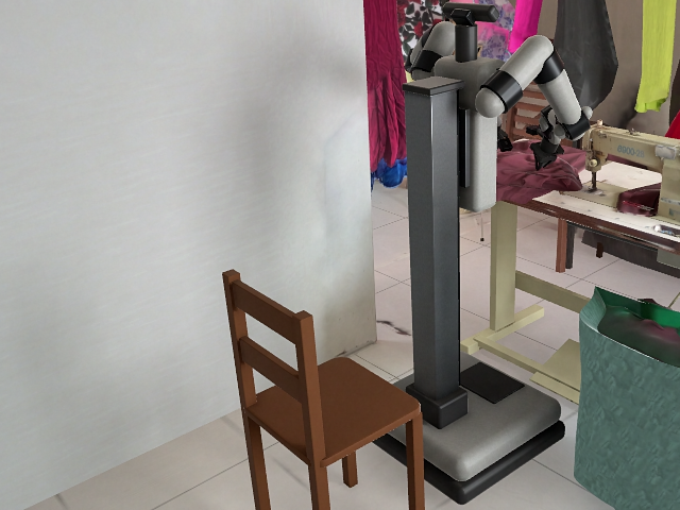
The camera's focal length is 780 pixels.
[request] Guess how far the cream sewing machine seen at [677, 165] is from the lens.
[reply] 2.22 metres
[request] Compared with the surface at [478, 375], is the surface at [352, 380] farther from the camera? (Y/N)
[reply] N
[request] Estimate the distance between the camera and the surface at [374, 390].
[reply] 2.10 metres
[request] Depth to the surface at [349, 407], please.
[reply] 2.04 metres
